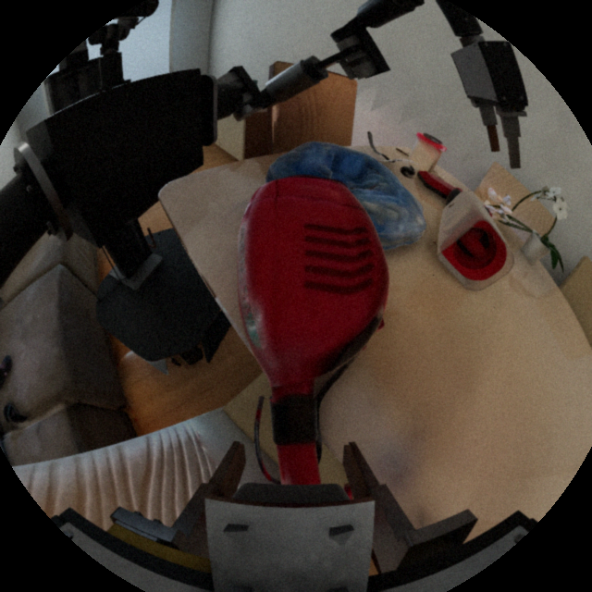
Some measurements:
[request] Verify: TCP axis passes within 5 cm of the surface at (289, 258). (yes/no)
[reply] no
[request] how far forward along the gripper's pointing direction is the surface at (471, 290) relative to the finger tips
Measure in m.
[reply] In the gripper's forward direction, the gap from the tips to the surface at (471, 290) measures 0.185 m.
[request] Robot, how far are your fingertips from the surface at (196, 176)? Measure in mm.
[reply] The surface at (196, 176) sits 446 mm from the gripper's fingertips.
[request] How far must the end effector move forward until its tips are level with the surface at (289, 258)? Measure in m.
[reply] Looking down the gripper's axis, the fingertips are behind the surface at (289, 258) by 0.018 m.
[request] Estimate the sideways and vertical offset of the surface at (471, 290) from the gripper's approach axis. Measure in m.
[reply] The in-plane displacement from the gripper axis to the surface at (471, 290) amounts to 0.296 m right and 0.119 m up.
